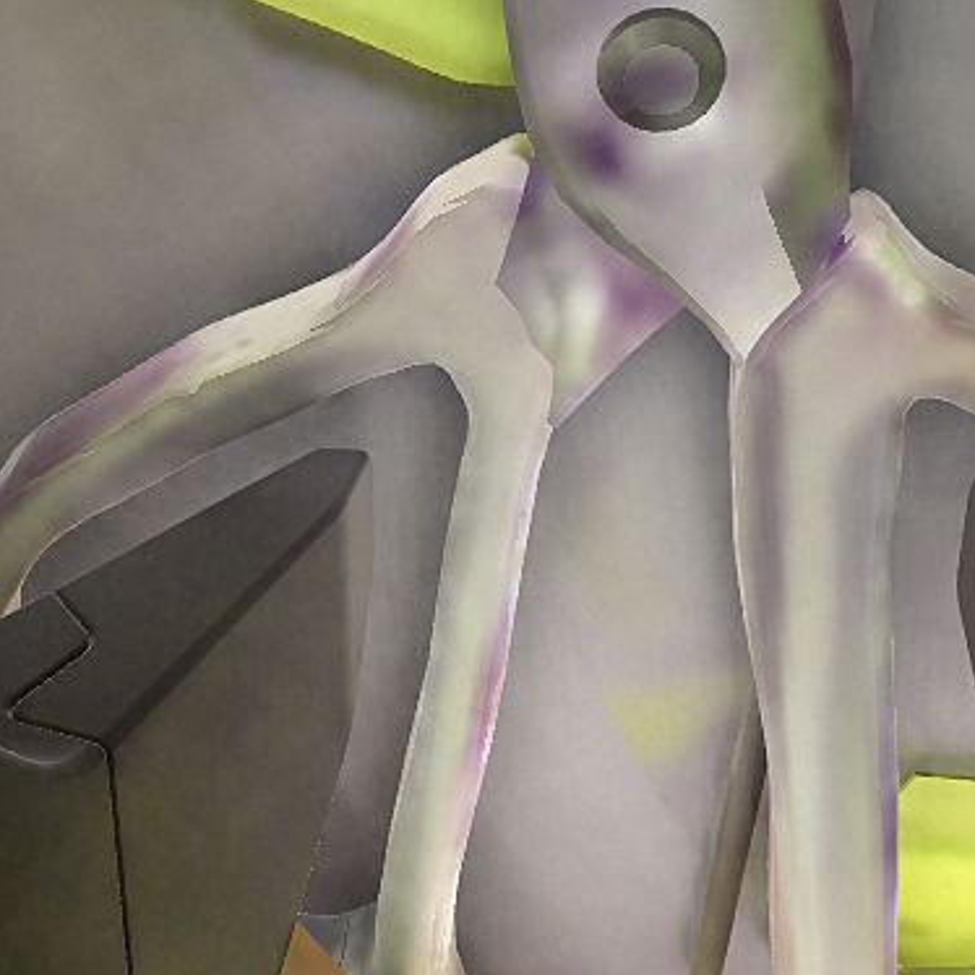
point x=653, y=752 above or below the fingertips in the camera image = below
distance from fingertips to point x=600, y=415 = 1.0 cm
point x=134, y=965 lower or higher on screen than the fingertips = lower
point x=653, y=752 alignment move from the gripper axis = right by 0.1 cm; down by 2.8 cm
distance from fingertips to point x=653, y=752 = 3.0 cm
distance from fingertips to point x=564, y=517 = 1.1 cm
